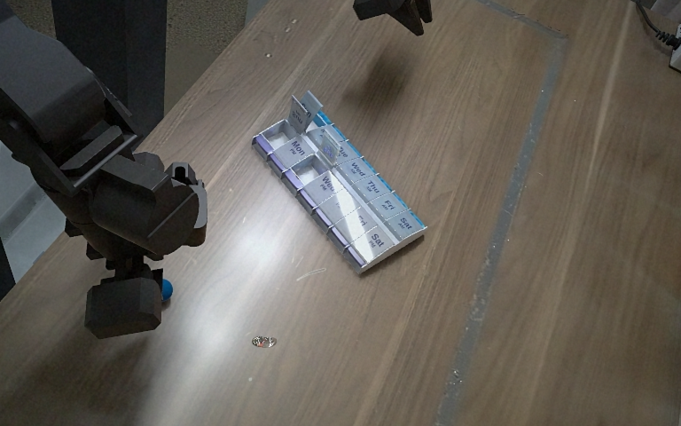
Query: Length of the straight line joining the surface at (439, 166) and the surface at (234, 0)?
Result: 163.0 cm
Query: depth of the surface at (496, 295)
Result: 83.1 cm
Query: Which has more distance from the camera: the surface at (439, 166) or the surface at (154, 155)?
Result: The surface at (439, 166)
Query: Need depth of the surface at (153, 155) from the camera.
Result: 66.7 cm
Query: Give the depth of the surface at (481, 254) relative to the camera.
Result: 86.1 cm
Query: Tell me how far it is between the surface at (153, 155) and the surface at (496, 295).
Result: 44.3 cm
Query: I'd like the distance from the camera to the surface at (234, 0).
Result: 232.6 cm
